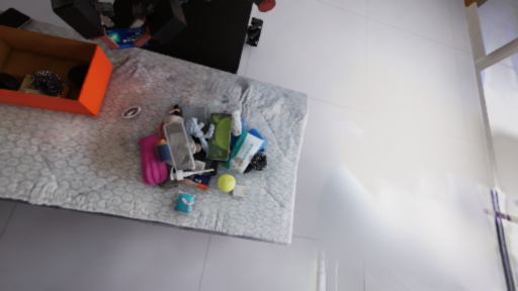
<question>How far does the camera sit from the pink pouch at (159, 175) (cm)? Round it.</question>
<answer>69</answer>
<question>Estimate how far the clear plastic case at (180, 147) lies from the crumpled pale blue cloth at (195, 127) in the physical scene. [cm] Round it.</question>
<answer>7</answer>
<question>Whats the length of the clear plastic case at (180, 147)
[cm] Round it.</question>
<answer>15</answer>
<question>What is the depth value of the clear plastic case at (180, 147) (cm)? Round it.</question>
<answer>70</answer>
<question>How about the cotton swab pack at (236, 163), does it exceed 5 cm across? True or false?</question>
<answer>true</answer>
